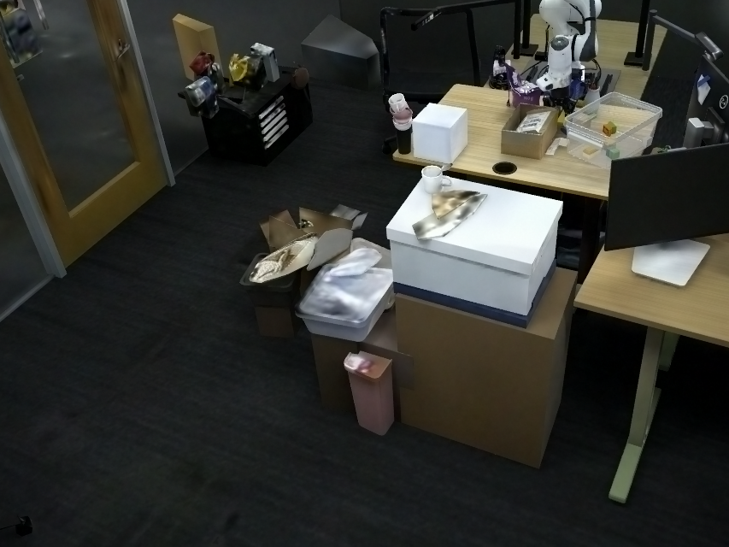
Q: What's the depth to the spot at pixel (229, 381)?
A: 3.51 m
Q: Where along the depth axis is the white cube box at (438, 145), counting from the camera?
A: 3.11 m
Q: Please report the distance between the lens and the white storage box at (479, 295).
A: 2.66 m
Q: Given the desk monitor at (683, 187) and the clear plastic bin at (587, 138), return the one closer to the camera.
A: the desk monitor
Q: Would the spot at pixel (569, 282) be farther from the viewpoint than the purple snack bag at (527, 89)?
A: no
